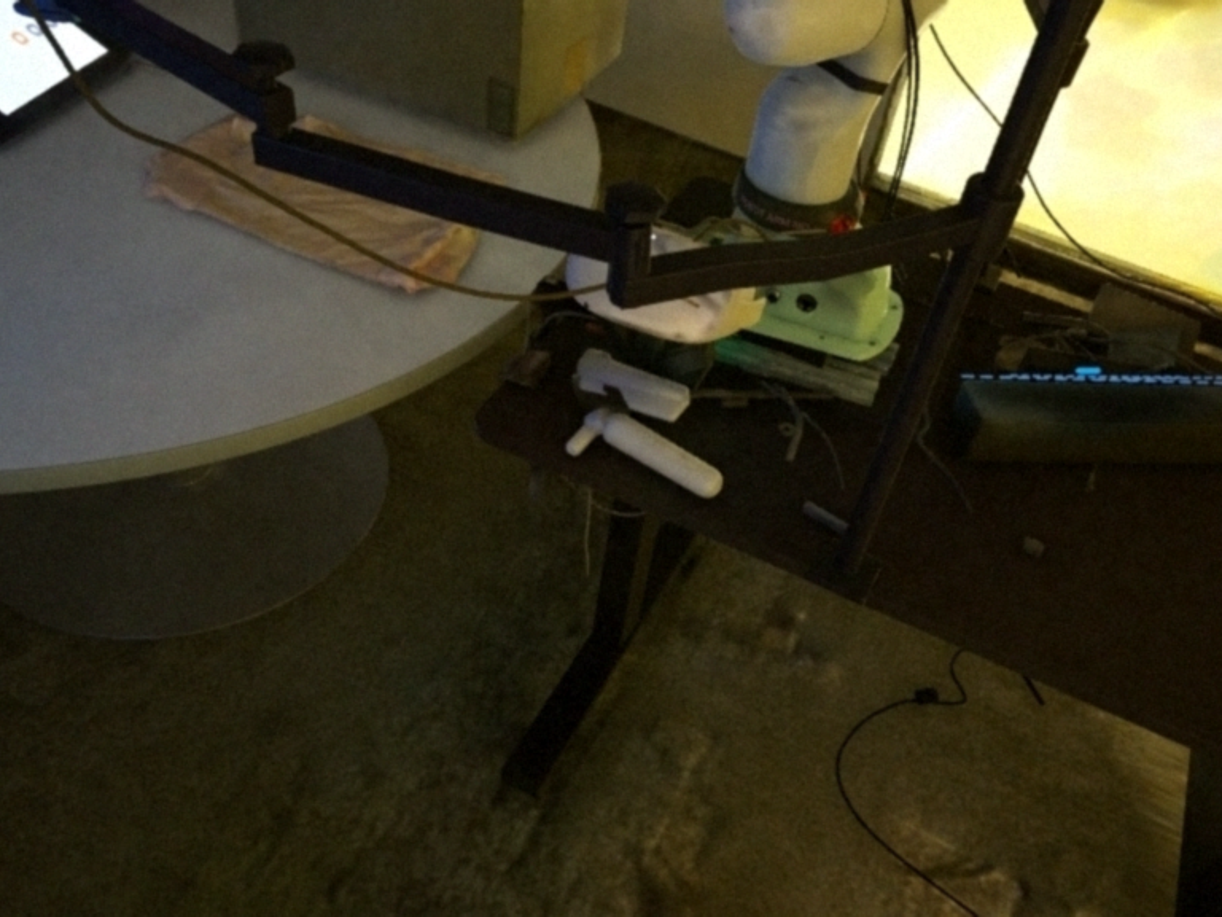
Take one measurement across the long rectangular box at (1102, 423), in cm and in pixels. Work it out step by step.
True size ~ 8.7 cm
Edge pixels: (1102, 463), (1103, 383)
Size in pixels = sqrt((1103 - 1102)**2 + (463 - 383)**2) = 80 px
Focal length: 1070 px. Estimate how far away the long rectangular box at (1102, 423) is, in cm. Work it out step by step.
Distance from the camera = focal length * true size / size in pixels = 1070 * 8.7 / 80 = 116.4 cm
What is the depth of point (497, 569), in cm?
188.8
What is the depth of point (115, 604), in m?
1.717
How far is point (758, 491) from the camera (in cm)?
106.9
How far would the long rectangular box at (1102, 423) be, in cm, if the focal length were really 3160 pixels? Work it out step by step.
Distance from the camera = focal length * true size / size in pixels = 3160 * 8.7 / 80 = 343.6 cm
